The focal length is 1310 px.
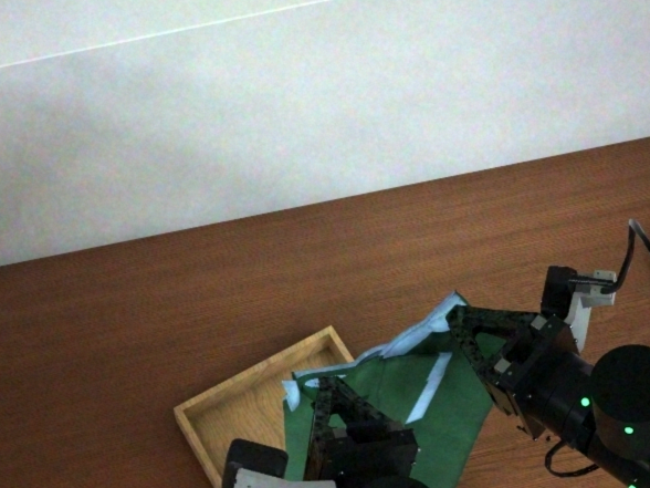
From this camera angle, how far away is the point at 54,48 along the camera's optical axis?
1.33 meters

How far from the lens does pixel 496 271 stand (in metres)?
1.64

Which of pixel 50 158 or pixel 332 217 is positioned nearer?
pixel 50 158

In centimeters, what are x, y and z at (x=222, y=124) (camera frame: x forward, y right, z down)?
(149.8, -11.7, -13.7)

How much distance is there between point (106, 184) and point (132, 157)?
0.06m

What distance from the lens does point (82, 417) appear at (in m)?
1.54

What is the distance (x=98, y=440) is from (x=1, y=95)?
1.397 ft

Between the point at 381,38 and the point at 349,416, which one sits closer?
the point at 349,416

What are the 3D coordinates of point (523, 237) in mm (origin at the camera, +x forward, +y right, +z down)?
(1667, 253, -8)

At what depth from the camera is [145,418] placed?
154.4cm

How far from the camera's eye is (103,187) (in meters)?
1.55

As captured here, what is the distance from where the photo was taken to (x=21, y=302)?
1621 millimetres

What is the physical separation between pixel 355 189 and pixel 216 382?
315 millimetres

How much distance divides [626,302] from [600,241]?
0.295ft

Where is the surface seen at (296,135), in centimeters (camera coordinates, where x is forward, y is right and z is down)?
(155.2, -3.3, -12.9)

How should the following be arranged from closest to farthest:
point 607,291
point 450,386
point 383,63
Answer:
point 607,291, point 450,386, point 383,63

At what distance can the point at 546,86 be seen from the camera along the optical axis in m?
1.59

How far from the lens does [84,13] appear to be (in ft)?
4.45

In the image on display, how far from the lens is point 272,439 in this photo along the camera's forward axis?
1.53 meters

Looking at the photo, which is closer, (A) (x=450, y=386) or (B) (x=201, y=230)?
(A) (x=450, y=386)

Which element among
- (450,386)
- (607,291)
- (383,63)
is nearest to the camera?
(607,291)

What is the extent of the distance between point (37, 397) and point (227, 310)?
251 millimetres

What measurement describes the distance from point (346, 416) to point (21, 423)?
2.238 feet
